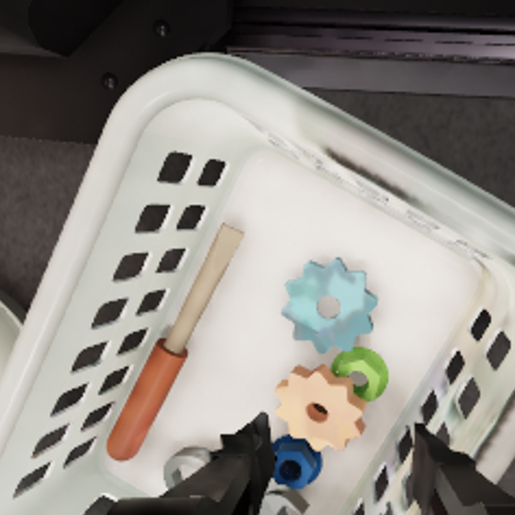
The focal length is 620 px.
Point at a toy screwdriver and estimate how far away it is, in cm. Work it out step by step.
Position in the image: (121, 448)
Opposite edges: (116, 460), (232, 226)
Size in pixels = √((232 - 116)² + (460 - 226)²) = 261 px
True size ≈ 15.3 cm
Distance from the camera = focal length × true size / size in pixels = 620 × 15.3 / 261 = 36.3 cm
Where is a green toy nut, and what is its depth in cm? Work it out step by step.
Position in the image: (343, 365)
Opposite edges: (343, 351), (384, 391)
Size in pixels = √((384 - 343)² + (391 - 351)²) = 57 px
True size ≈ 3.2 cm
Distance from the camera = focal length × true size / size in pixels = 620 × 3.2 / 57 = 34.8 cm
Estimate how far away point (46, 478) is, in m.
0.33
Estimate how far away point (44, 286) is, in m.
0.24
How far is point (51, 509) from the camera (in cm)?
33.6
